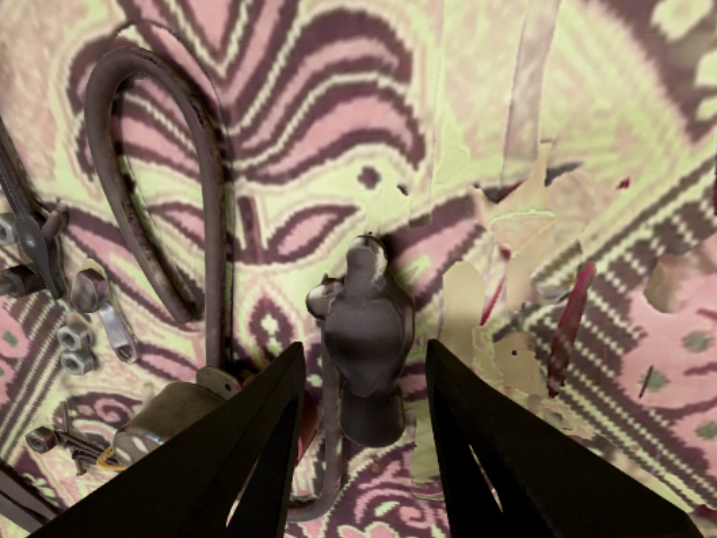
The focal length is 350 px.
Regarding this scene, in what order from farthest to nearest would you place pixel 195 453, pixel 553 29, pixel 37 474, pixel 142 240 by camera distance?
pixel 37 474 > pixel 142 240 > pixel 553 29 > pixel 195 453

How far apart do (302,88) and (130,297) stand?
0.12 metres

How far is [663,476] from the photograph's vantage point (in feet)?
0.40

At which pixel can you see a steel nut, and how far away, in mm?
(73,363), 183 mm

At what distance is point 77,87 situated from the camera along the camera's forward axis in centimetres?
13.8

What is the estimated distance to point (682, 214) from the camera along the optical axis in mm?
97

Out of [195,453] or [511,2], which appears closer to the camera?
[195,453]

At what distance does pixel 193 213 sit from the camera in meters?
0.14

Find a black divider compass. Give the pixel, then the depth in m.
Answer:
[41, 235], 0.159 m

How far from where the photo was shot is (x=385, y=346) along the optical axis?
11.1 centimetres

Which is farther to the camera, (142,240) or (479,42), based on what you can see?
(142,240)

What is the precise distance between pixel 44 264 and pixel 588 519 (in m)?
0.21

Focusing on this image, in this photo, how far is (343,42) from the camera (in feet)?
0.36

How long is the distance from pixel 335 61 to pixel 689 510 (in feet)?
0.69

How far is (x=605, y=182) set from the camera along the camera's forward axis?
0.10 meters

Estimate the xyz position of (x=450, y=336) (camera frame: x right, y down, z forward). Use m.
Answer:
(0.036, 0.026, 0.129)

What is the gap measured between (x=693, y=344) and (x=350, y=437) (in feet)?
0.40

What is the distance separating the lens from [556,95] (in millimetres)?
97

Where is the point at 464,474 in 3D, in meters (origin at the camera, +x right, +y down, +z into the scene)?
(0.029, 0.055, 0.089)
